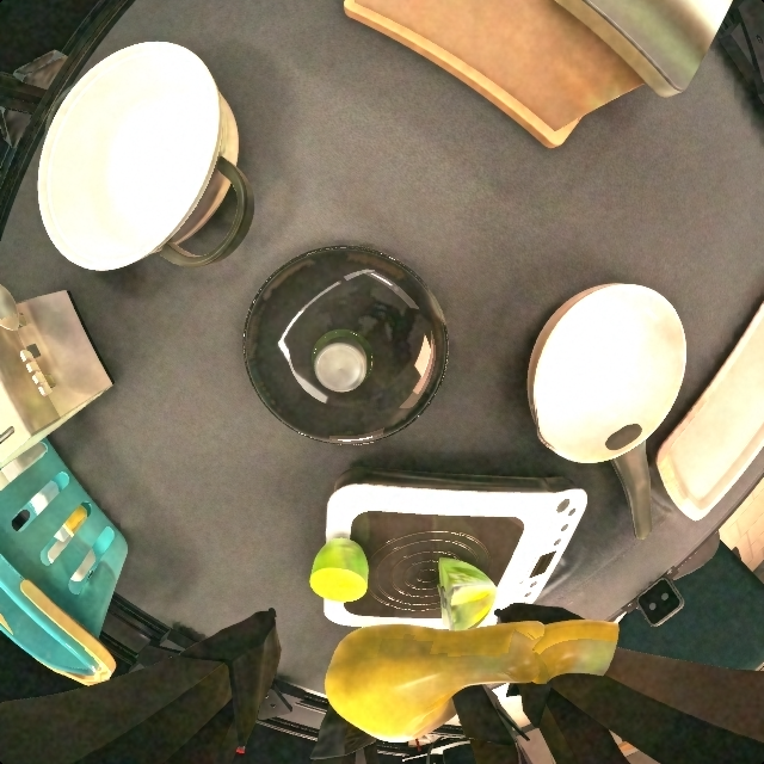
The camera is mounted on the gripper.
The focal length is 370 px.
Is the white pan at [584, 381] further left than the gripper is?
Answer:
No
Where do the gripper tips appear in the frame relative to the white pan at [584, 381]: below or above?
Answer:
Below
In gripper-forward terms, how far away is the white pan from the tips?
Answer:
About 139 millimetres
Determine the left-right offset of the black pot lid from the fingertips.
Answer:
Left 13 millimetres
